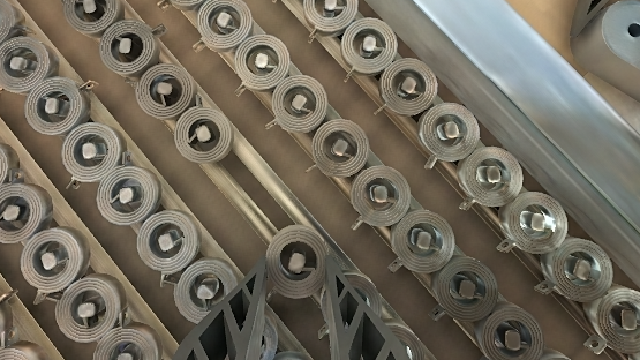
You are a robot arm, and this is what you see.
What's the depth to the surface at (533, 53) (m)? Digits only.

0.149

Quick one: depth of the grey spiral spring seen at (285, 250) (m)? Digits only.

0.151

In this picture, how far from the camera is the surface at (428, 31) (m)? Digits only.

0.157

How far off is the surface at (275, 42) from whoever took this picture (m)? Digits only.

0.156

